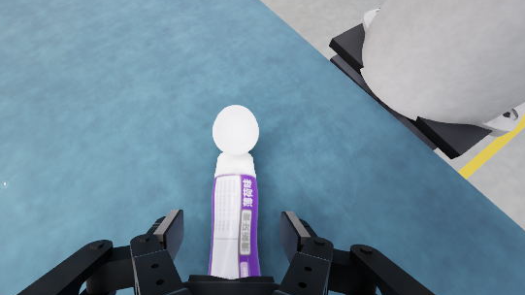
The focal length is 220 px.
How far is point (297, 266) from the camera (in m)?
0.077
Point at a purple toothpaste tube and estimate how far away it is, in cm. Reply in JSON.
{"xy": [243, 255], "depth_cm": 14.5}
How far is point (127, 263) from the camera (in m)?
0.097
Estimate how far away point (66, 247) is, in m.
0.176
